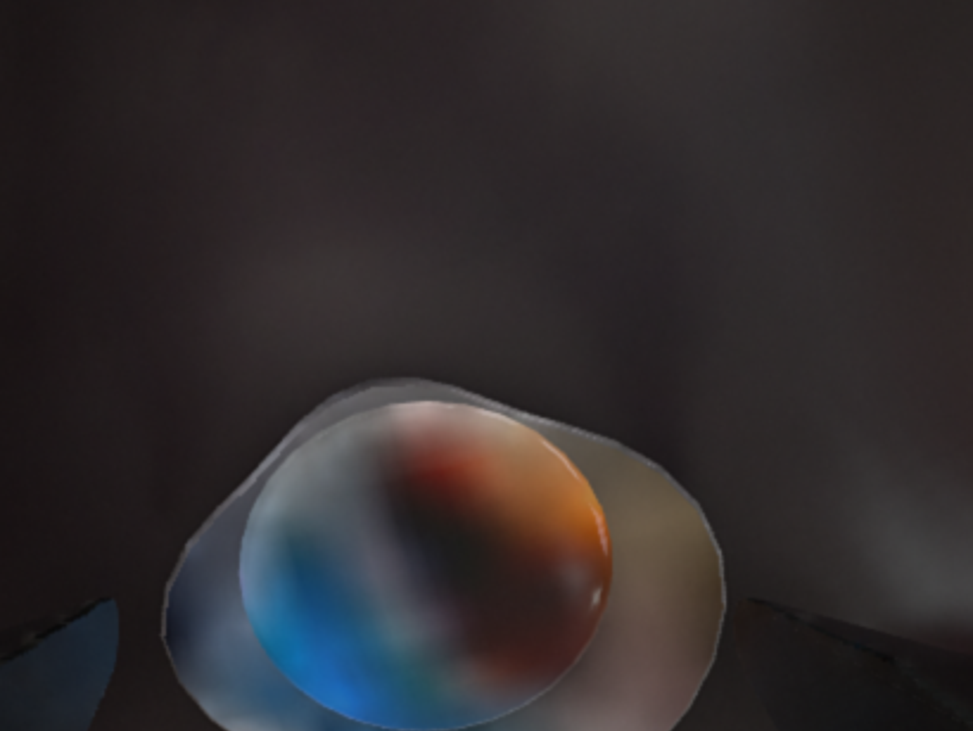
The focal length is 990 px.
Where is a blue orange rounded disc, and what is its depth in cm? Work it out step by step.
Pixel: (440, 613)
Edges: (201, 524), (697, 692)
Span in the image = sqrt((697 - 201)^2 + (692 - 524)^2) = 524 px
Actual span ≈ 6.5 cm
Depth = focal length * actual span / span in the image = 990 * 6.5 / 524 = 12.3 cm
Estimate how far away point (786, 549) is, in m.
0.121
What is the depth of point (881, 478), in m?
0.119
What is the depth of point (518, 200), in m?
0.110
